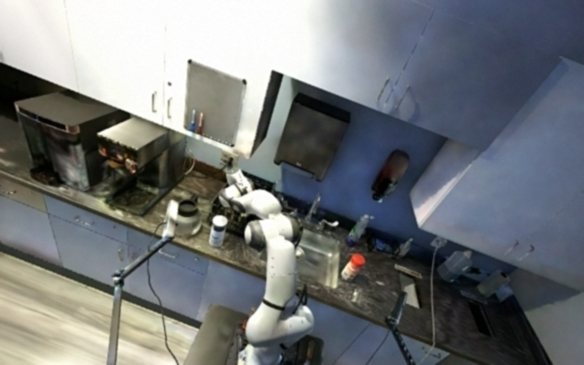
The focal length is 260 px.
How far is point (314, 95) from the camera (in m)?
1.475
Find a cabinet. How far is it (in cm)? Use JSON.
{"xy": [269, 110], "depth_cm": 145.6}
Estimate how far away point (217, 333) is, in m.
1.212
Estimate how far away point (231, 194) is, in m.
1.276
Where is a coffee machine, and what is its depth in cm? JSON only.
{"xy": [134, 149], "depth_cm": 122.2}
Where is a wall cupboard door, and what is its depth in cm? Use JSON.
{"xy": [236, 67], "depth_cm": 117.0}
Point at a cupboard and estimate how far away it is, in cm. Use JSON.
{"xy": [81, 248], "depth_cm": 166.8}
